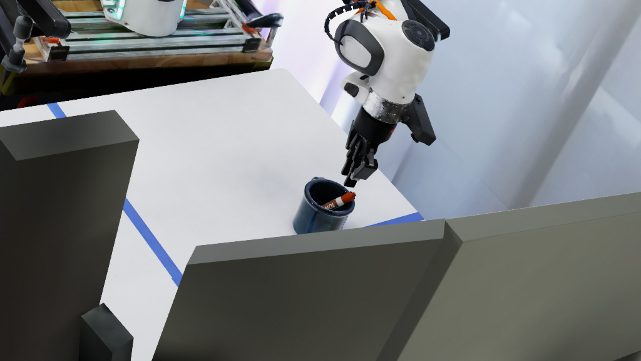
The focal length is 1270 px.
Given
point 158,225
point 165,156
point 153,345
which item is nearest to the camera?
point 153,345

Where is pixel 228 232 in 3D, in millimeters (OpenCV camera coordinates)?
(-176, 99, 2433)

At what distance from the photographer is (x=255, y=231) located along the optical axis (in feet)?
8.074

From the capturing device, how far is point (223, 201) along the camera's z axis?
8.188 ft

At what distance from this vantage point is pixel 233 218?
2.468 meters

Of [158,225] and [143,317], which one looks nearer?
[143,317]

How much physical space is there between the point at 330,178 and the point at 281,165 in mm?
110

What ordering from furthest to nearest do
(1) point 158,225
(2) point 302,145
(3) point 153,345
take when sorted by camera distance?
1. (2) point 302,145
2. (1) point 158,225
3. (3) point 153,345

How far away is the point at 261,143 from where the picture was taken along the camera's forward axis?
8.797ft

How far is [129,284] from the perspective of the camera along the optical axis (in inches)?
88.10

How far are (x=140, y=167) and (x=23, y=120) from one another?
0.801 ft

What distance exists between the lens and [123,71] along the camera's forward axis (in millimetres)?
2720

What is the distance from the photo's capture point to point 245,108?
2755 millimetres

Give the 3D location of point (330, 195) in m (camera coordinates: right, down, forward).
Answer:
(0.021, 0.029, 2.523)

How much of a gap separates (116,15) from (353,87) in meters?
0.641

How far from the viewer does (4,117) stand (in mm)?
2458

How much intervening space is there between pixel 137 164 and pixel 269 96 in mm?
443

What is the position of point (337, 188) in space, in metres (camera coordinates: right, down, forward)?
(0.034, 0.015, 2.509)

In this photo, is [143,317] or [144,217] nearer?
[143,317]

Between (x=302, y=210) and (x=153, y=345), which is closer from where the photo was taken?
(x=153, y=345)

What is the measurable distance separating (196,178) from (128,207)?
0.186 metres

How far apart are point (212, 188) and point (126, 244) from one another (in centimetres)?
26.6

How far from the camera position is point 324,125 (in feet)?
9.224
